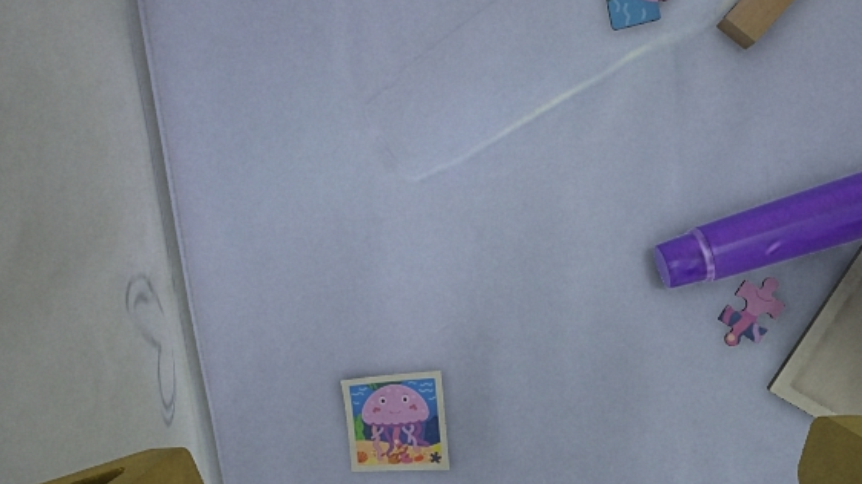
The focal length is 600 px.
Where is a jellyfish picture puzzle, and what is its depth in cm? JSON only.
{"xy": [408, 415], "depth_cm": 40.8}
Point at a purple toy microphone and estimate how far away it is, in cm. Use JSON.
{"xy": [793, 224], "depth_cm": 34.4}
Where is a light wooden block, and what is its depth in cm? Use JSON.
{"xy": [753, 22], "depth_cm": 35.7}
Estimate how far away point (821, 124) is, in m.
0.37
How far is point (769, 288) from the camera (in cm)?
38.2
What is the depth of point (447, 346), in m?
0.40
